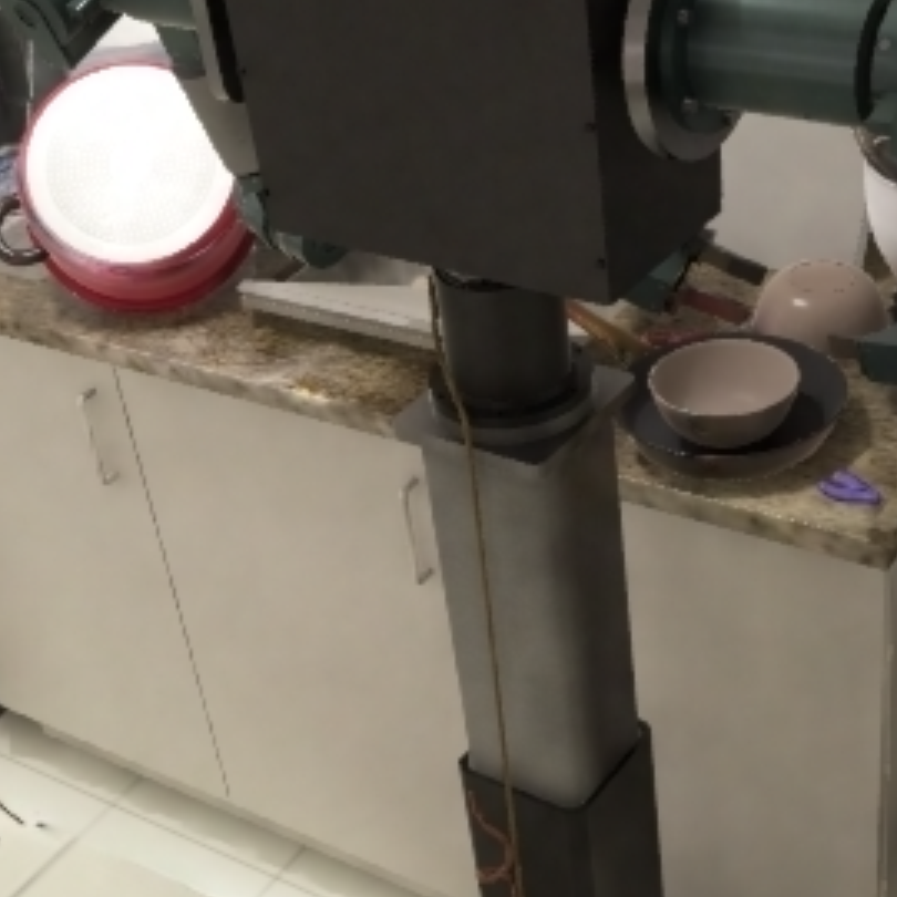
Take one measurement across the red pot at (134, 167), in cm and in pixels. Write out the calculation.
Actual size ≈ 28.5 cm
Edge pixels: (44, 100), (168, 308)
Apparent size = √((168 − 44)² + (308 − 100)²) = 242 px
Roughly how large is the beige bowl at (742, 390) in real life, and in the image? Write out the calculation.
Actual size ≈ 15.2 cm
Edge pixels: (651, 393), (797, 393)
Apparent size = 797 − 651 = 146 px
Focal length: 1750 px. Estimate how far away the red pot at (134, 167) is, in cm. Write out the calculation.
Depth = focal length × actual size / apparent size = 1750 × 28.5 / 242 = 206.1 cm
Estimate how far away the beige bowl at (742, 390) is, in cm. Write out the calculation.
Depth = focal length × actual size / apparent size = 1750 × 15.2 / 146 = 182.2 cm
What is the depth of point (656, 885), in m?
1.757
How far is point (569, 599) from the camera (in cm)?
147.2
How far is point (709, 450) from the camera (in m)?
1.749
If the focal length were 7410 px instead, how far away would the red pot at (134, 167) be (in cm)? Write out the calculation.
Depth = focal length × actual size / apparent size = 7410 × 28.5 / 242 = 872.7 cm
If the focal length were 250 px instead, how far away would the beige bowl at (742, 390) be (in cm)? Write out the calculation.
Depth = focal length × actual size / apparent size = 250 × 15.2 / 146 = 26.0 cm
